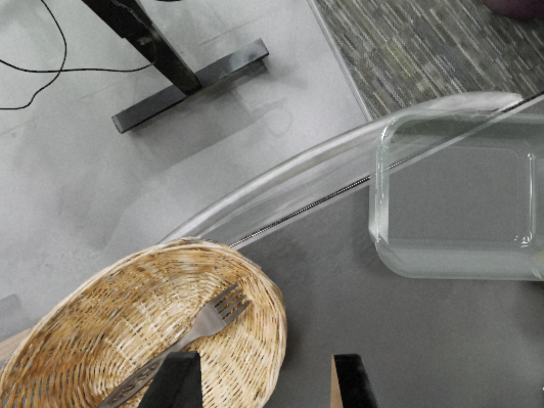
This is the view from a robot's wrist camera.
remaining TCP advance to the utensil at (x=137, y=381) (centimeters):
16.9
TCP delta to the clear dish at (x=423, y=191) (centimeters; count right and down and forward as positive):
(12.7, -0.3, 22.0)
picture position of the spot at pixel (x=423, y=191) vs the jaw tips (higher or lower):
higher
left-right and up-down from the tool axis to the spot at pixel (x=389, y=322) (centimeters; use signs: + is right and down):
(9.4, 11.9)
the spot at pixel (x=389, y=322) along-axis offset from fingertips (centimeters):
20.5
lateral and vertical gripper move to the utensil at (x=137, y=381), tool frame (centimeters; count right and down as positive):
(-12.5, 14.8)
